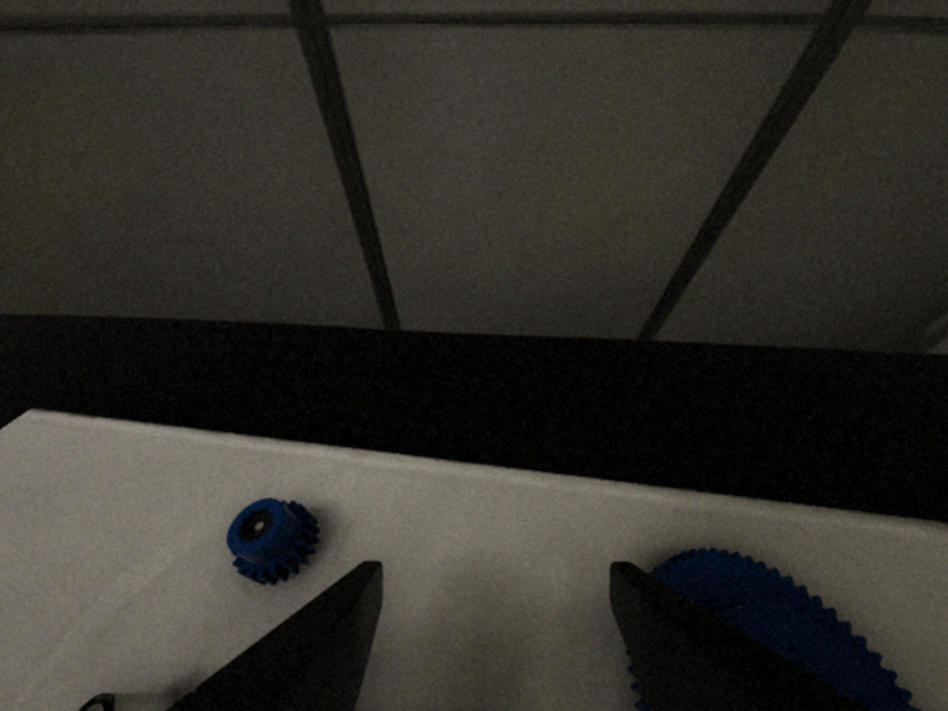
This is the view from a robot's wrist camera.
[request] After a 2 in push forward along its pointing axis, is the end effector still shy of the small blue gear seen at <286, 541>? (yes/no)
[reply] No
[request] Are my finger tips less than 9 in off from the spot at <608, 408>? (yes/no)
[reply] Yes
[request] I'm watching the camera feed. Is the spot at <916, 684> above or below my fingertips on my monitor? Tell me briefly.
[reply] The spot at <916, 684> appears below the fingertips in the picture.
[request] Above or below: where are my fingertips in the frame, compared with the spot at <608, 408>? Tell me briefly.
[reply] In the frame, the fingertips are below the spot at <608, 408>.
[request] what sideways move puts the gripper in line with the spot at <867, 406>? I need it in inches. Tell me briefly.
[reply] That's 7.6 in right.
